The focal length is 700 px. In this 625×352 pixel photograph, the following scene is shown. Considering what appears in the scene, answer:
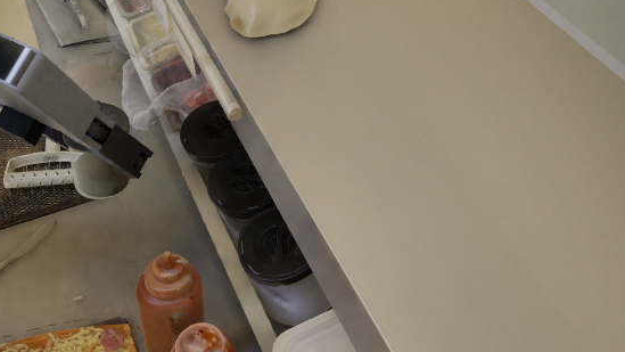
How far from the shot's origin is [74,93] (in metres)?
0.645

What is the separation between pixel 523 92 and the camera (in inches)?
27.14

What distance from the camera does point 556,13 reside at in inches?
31.81

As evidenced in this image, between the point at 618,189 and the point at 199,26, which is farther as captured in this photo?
the point at 199,26

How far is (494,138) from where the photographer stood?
63.5 cm

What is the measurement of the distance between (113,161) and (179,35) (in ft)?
0.541

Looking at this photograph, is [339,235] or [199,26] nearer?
[339,235]

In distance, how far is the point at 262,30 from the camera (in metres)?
0.717

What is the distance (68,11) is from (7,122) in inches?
37.53

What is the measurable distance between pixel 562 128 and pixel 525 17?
19.3 cm

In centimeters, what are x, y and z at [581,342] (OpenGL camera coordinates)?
(18.4, -11.4, -48.3)

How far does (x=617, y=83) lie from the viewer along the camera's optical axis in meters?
0.714

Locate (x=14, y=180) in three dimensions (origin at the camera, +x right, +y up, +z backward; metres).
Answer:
(-0.488, -0.007, -1.138)

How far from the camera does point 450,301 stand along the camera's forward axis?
498 millimetres

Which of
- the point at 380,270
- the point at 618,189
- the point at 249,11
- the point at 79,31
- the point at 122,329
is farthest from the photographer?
the point at 79,31

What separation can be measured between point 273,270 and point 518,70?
1.187ft

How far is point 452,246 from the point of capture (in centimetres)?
53.6

